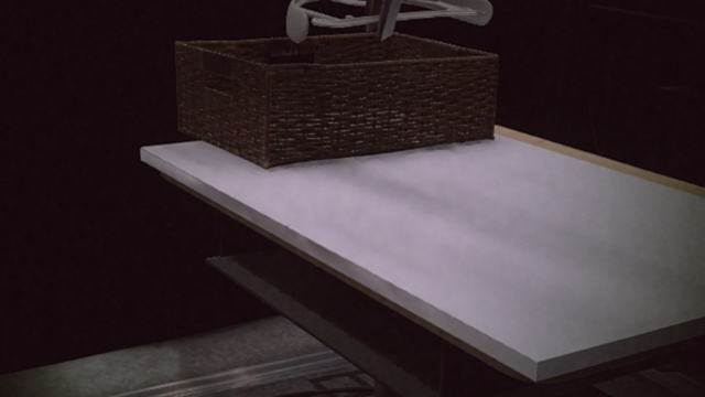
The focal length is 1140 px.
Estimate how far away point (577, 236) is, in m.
1.198
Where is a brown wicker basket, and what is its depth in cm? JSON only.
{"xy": [241, 103], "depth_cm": 145.7}
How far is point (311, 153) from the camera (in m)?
1.461
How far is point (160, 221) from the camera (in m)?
2.428
